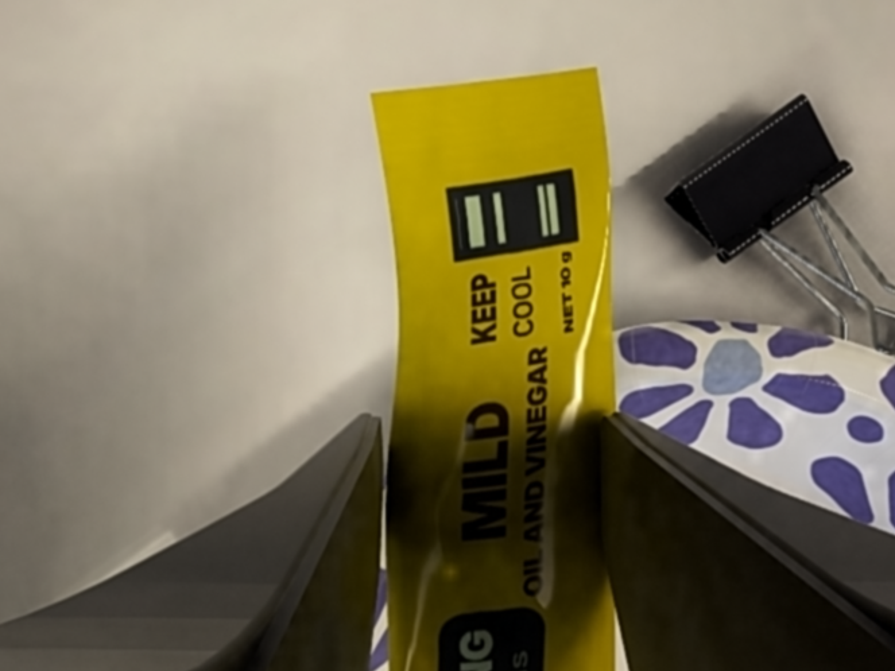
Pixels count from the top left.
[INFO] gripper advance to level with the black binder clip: 8 cm
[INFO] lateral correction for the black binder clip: Right
